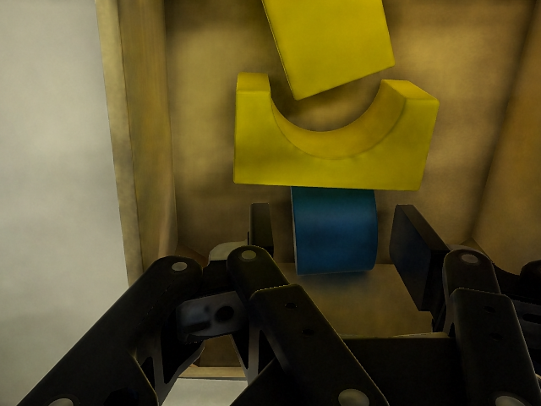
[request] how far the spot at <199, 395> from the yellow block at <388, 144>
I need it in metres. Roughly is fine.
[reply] 0.15
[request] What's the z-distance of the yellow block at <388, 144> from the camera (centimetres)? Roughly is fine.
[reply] 14
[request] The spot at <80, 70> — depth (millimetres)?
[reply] 159
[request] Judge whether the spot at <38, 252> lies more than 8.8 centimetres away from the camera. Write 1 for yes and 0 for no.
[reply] 1
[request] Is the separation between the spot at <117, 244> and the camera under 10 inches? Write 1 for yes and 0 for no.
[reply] 1
